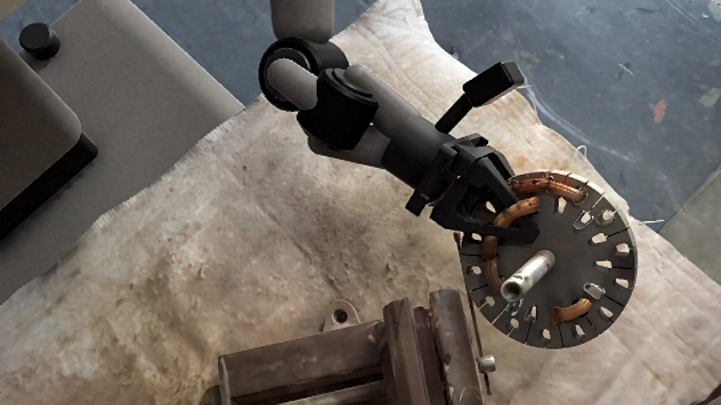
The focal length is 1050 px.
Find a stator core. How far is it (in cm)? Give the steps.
Location: (531, 277)
Opposite edges: (485, 194), (613, 322)
Apparent size = sqrt((613 - 485)^2 + (322 - 194)^2) = 181 px
Actual size ≈ 15.2 cm
Distance from the camera = focal length * actual size / apparent size = 1050 * 15.2 / 181 = 88.2 cm
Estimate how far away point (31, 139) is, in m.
0.909
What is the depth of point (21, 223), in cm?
121.0
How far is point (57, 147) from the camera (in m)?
0.949
